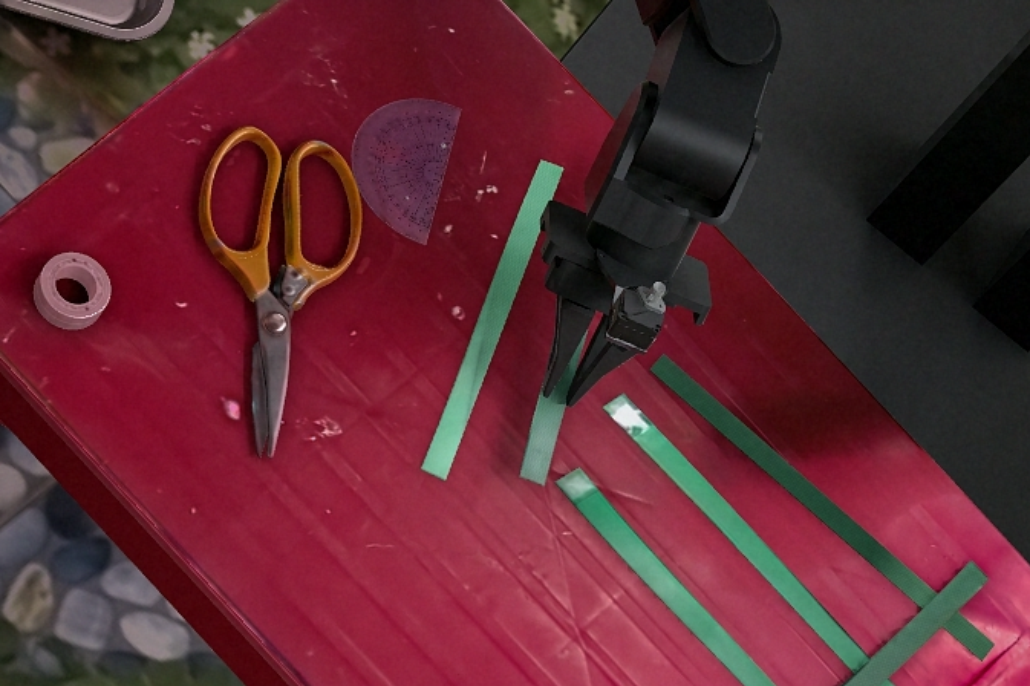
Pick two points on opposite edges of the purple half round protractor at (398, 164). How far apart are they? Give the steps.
Real size ≈ 5.8 cm
Opposite edges: (352, 152), (443, 176)
Apparent size = √((443 - 352)² + (176 - 152)²) = 94 px
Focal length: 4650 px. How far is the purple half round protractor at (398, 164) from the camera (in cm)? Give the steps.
Depth = focal length × real size / apparent size = 4650 × 5.8 / 94 = 286.9 cm
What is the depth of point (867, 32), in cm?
325.1
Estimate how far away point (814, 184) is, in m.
3.18
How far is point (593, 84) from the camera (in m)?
3.15
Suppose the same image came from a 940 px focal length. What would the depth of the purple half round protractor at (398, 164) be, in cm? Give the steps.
Depth = focal length × real size / apparent size = 940 × 5.8 / 94 = 58.0 cm
